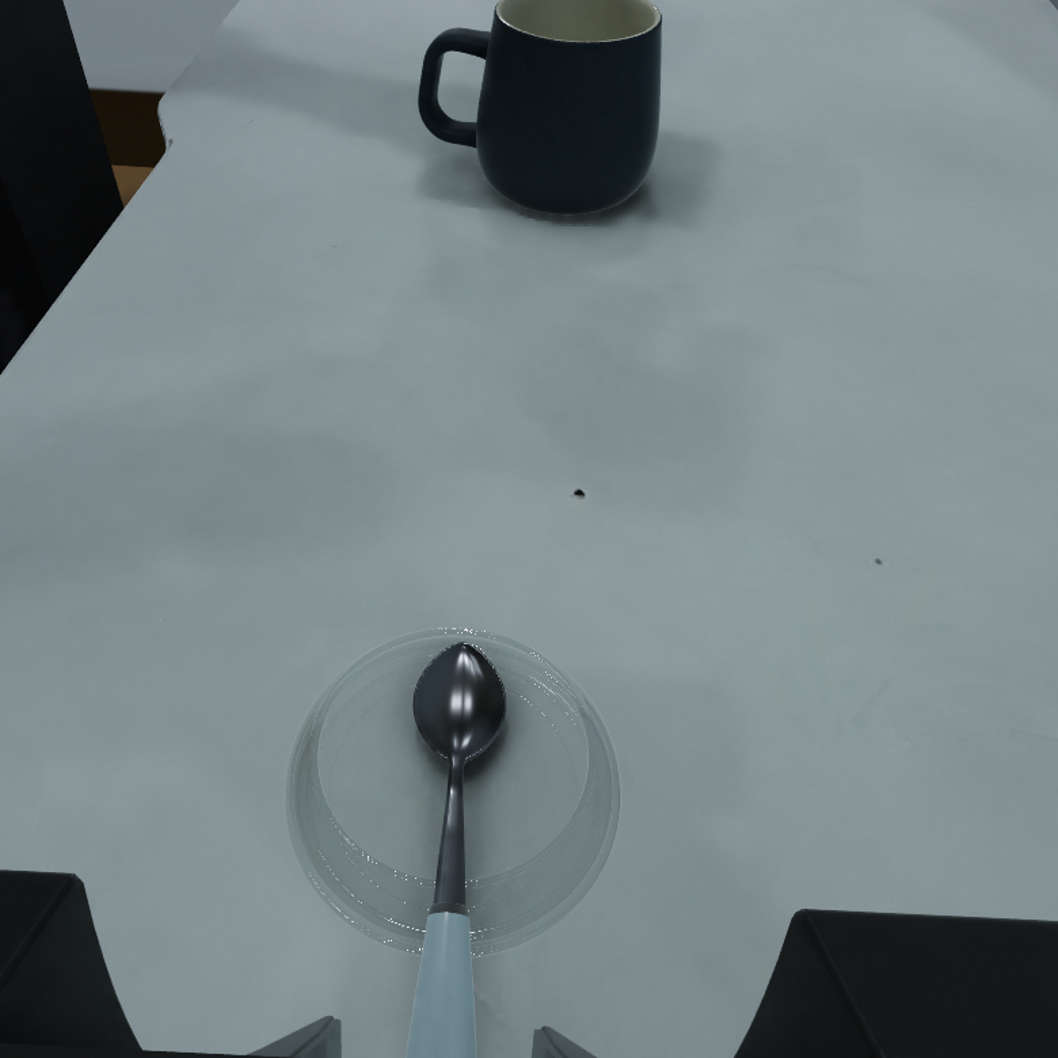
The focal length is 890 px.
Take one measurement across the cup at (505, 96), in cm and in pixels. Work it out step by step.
Physical size ≈ 12.7 cm
Endpoints: (418, 94), (660, 101)
Apparent size = √((660 − 418)² + (101 − 94)²) = 242 px
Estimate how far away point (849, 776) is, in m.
0.259
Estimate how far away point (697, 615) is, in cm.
29.7
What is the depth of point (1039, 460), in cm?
34.8
